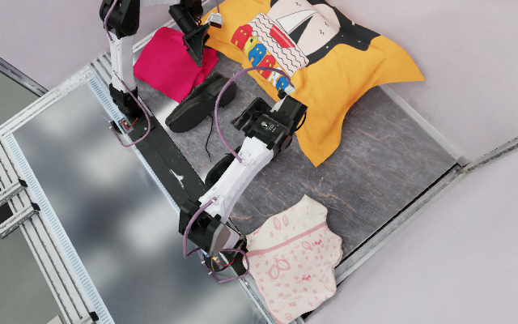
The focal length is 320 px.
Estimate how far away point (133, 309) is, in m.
1.00
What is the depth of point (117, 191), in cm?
111.5
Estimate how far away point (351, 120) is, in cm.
111.2
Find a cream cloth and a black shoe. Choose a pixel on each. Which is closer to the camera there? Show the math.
Cream cloth: at (296, 284), depth ~ 95.2 cm
Black shoe: at (199, 110), depth ~ 110.0 cm
Comparison: 95.2 < 110.0
Closer: cream cloth
